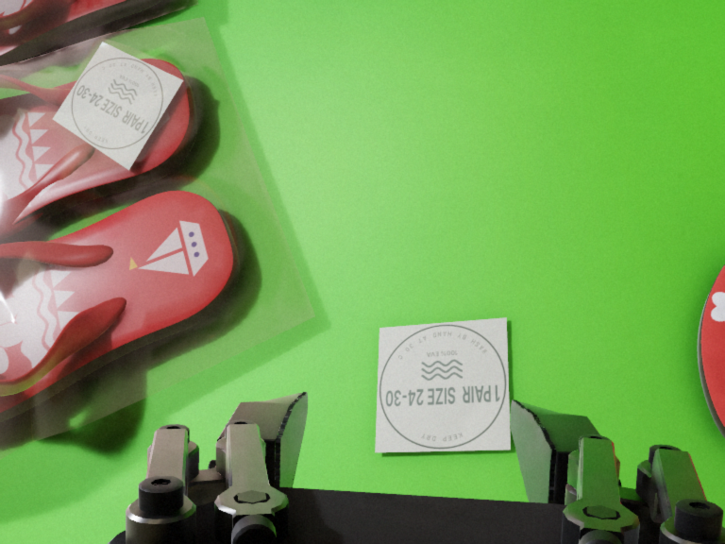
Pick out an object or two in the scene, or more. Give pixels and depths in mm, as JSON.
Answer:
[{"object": "paper label", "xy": [461, 386], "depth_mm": 320}]

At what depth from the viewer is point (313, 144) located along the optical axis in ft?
1.222

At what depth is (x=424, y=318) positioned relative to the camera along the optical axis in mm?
334

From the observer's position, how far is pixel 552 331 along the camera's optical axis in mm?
322

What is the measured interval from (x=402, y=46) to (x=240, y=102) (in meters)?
0.076

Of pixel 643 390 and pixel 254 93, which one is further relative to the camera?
pixel 254 93

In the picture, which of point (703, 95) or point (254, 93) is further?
point (254, 93)

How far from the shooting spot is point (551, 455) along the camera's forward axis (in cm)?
17.9

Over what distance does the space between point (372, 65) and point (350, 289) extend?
0.104 m

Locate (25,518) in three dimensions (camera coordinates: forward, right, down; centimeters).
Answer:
(34.3, -13.4, 9.7)

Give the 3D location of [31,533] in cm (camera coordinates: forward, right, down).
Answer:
(34.0, -13.0, 10.3)

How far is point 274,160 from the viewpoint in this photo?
37.4cm

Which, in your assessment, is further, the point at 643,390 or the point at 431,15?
the point at 431,15

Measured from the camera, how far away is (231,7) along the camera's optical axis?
40.8 centimetres

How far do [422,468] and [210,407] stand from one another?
0.288 feet

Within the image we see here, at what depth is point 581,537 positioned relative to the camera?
12.3 centimetres

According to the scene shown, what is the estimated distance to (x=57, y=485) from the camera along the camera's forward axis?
0.345 metres
